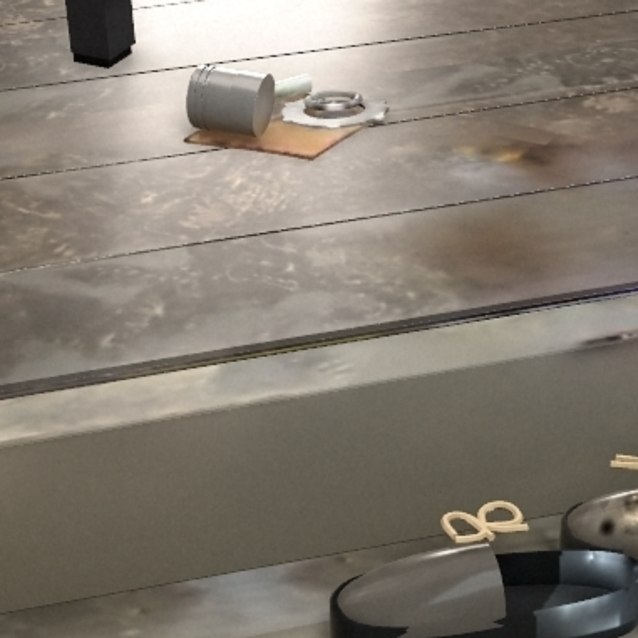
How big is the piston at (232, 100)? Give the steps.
Actual span ≈ 8.8 cm
Opposite edges: (187, 94), (272, 107)
Apparent span = √((272 - 187)² + (107 - 94)²) = 86 px
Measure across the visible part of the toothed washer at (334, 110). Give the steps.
Actual span ≈ 10.8 cm
Opposite edges: (281, 110), (386, 110)
Apparent span = 386 - 281 = 105 px
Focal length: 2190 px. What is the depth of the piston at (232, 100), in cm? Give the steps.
Distance from the camera = focal length × actual span / apparent span = 2190 × 8.8 / 86 = 224.1 cm
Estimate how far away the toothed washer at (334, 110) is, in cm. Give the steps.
Distance from the camera = focal length × actual span / apparent span = 2190 × 10.8 / 105 = 225.3 cm
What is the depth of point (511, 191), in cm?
211.4
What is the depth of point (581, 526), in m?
1.848
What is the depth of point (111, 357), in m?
1.860
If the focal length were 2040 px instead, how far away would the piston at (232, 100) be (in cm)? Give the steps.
Distance from the camera = focal length × actual span / apparent span = 2040 × 8.8 / 86 = 208.7 cm
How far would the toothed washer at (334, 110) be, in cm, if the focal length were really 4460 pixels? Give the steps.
Distance from the camera = focal length × actual span / apparent span = 4460 × 10.8 / 105 = 458.7 cm
